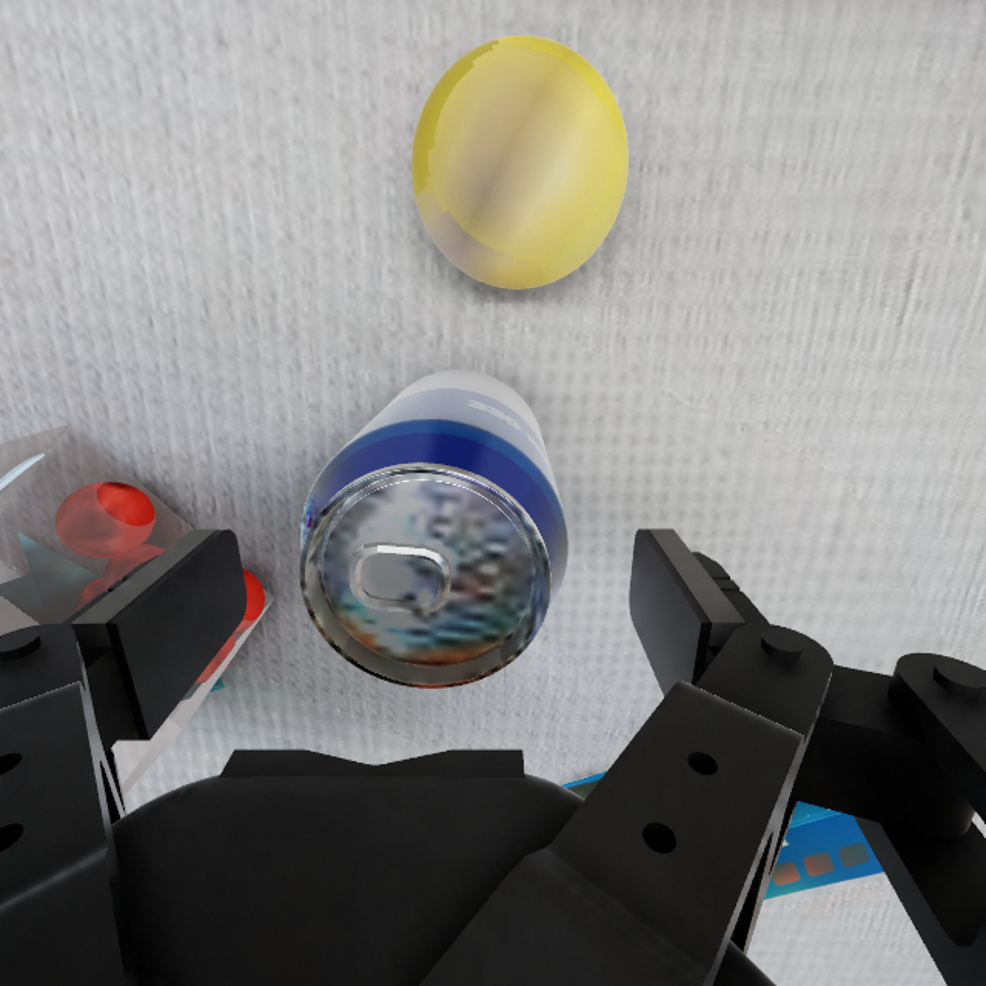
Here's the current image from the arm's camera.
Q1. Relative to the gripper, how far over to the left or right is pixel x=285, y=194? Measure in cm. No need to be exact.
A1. left by 6

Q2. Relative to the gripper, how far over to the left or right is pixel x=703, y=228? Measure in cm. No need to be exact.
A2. right by 9

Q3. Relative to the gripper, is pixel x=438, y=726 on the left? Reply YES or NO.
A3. YES

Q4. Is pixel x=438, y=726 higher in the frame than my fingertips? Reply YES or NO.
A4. NO

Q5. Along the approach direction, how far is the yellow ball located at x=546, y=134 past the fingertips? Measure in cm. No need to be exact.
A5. 4

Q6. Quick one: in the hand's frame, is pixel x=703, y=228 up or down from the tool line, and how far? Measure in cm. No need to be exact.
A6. up by 8

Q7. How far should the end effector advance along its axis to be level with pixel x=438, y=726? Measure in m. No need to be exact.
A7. 0.10

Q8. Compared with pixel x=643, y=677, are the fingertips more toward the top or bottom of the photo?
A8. top

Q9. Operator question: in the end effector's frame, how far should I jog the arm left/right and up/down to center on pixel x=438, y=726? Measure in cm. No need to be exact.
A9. left by 2 / down by 15

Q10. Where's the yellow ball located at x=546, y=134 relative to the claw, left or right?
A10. right

